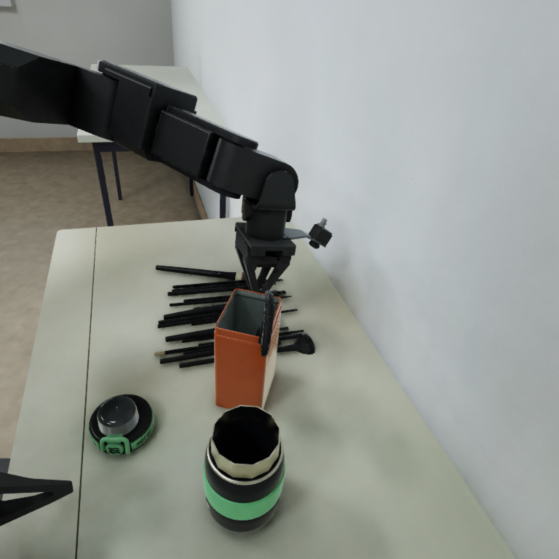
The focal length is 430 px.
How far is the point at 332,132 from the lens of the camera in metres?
0.754

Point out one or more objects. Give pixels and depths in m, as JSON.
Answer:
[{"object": "large black fan brush", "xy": [265, 330], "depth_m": 0.450}, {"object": "small black fan brush", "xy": [302, 345], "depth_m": 0.673}]

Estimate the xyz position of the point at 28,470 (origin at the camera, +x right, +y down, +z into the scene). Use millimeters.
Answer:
(-285, 216, 483)

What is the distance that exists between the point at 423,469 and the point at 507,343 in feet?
0.656

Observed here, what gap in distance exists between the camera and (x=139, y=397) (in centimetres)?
54.8

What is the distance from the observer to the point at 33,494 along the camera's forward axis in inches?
18.21

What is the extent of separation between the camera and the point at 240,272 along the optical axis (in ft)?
2.649

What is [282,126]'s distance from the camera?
1006 millimetres

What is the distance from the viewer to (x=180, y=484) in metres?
0.484

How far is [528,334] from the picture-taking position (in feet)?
1.324

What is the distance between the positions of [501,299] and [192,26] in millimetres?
2208

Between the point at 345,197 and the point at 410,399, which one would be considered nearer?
the point at 410,399

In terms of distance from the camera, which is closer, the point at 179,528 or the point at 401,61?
the point at 179,528

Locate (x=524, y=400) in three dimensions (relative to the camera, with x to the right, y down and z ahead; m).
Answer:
(0.239, 0.118, 0.417)

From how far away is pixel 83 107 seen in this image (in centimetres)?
64.2

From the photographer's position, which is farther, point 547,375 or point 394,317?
point 394,317

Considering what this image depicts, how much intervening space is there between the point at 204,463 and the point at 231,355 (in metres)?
0.131

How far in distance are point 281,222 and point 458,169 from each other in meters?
0.237
